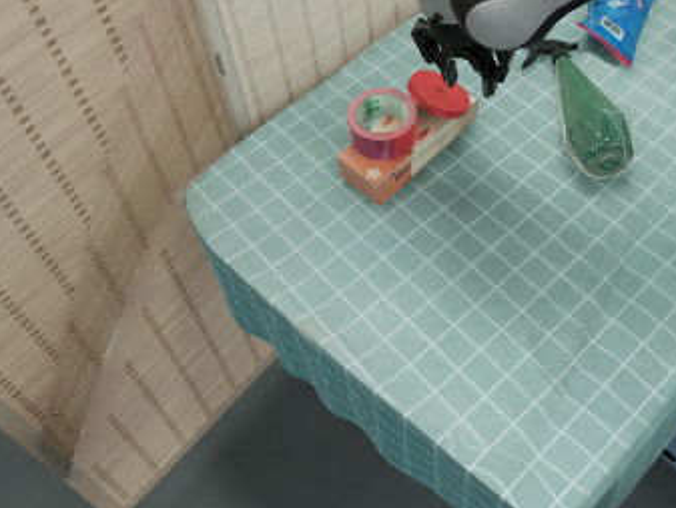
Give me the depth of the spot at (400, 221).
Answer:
1.181 m.
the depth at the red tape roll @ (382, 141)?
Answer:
1.148 m.
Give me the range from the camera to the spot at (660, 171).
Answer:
1.175 m.
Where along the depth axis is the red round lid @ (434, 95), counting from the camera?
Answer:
1.180 m.
